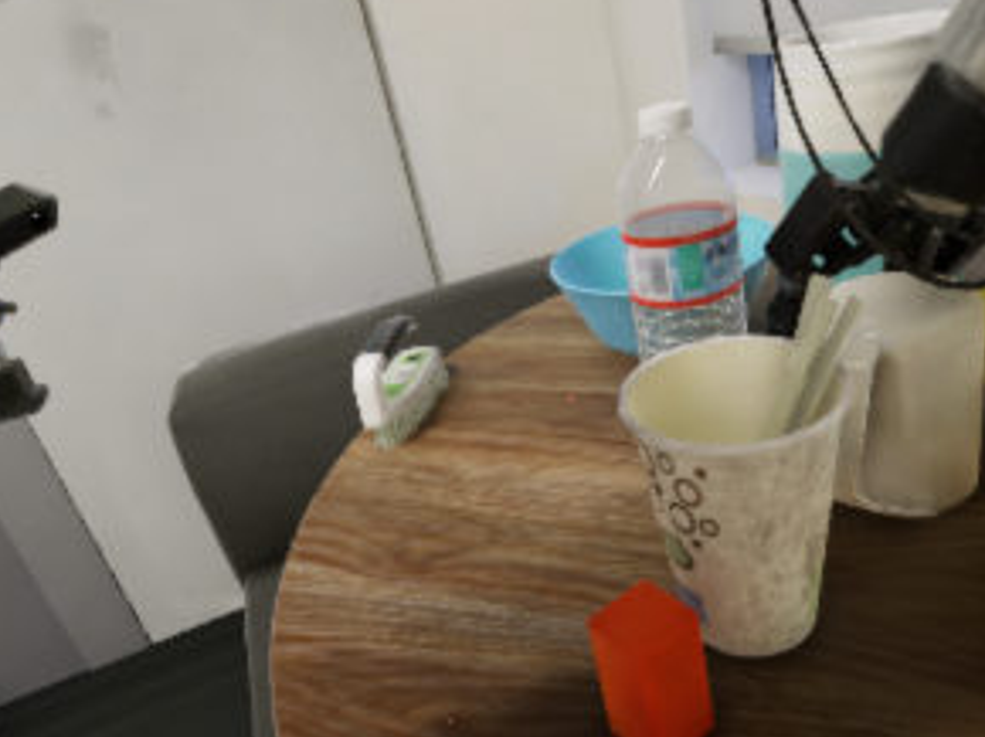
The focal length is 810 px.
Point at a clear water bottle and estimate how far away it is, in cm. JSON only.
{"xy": [667, 263], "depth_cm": 42.1}
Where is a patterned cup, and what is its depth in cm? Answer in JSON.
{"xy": [738, 551], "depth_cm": 30.6}
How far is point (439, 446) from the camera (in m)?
0.551
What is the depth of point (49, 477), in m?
1.804
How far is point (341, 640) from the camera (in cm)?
39.8
